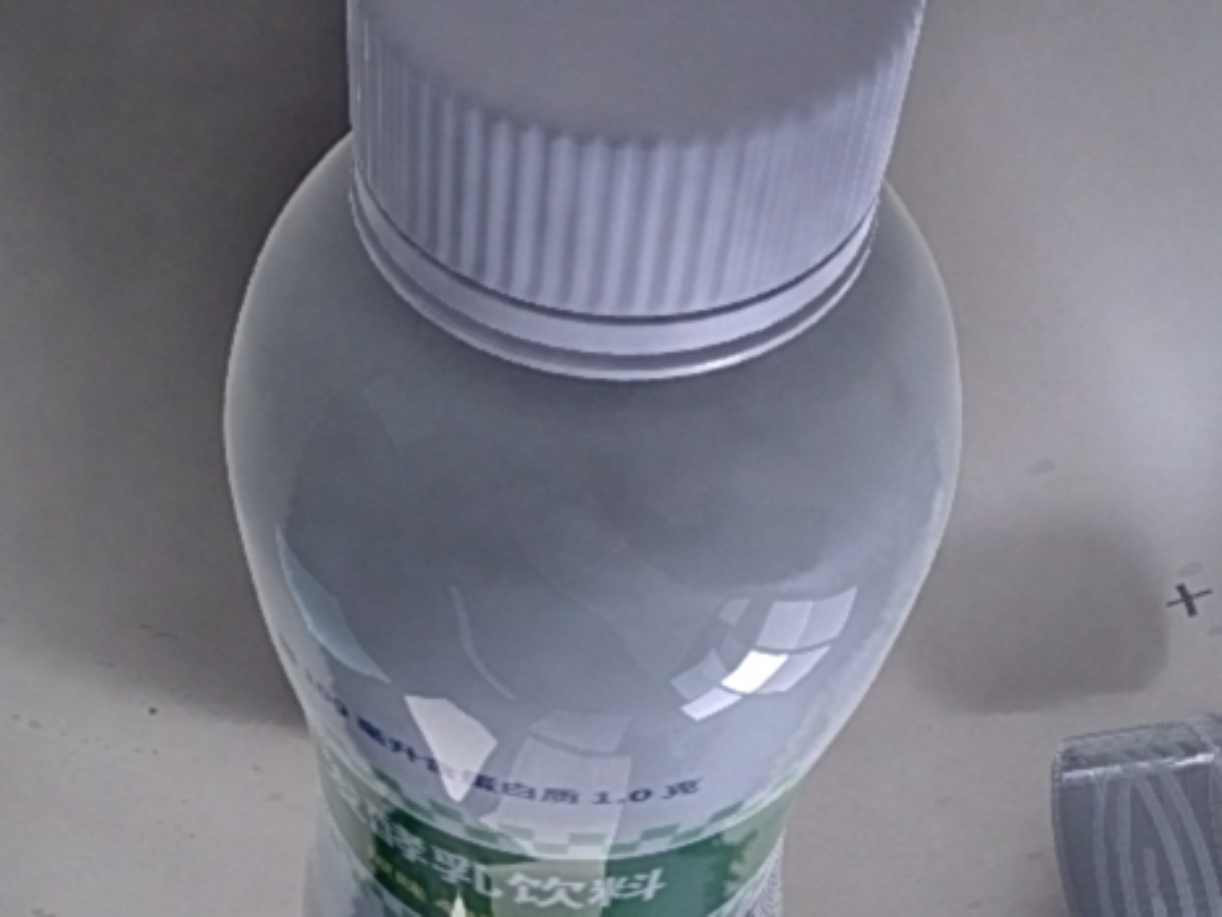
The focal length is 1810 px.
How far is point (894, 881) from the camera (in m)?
0.33
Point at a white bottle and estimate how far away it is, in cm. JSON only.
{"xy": [547, 871], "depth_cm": 17.0}
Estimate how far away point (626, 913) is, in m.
0.18
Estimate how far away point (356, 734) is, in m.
0.16
